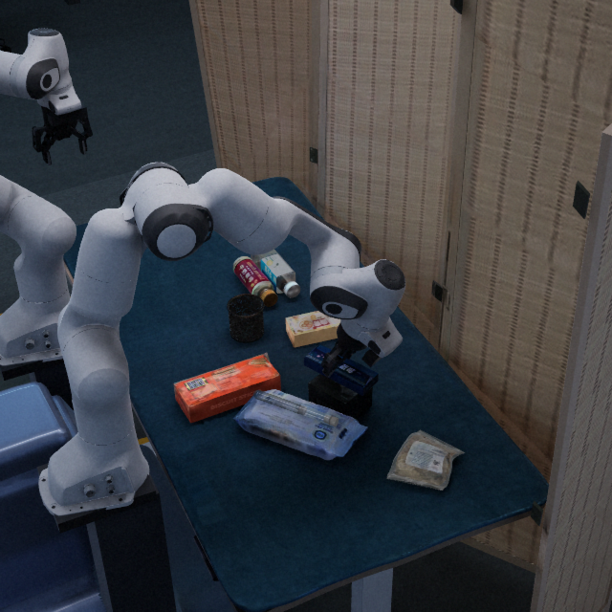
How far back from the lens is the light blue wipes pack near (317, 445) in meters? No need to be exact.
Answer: 2.3 metres
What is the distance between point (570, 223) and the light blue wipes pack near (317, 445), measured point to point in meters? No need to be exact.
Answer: 0.7 metres
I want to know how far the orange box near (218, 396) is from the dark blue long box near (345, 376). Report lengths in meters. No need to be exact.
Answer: 0.3 metres
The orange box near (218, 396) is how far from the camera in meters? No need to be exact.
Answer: 2.4 metres
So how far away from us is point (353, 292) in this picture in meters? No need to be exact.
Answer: 2.1 metres
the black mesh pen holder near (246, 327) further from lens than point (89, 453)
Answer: Yep
